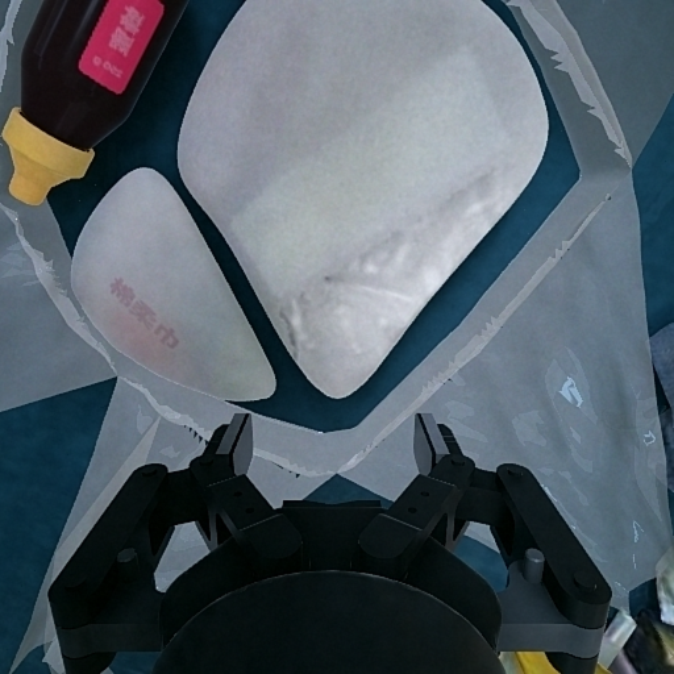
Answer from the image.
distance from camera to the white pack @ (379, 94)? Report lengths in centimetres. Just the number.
24.6

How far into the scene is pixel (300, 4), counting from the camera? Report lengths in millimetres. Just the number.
243

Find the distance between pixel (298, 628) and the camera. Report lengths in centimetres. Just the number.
7.4

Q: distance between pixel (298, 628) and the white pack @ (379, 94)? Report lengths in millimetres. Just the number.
248

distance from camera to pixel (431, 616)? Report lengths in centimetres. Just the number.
8.1

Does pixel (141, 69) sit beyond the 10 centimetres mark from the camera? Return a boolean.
True

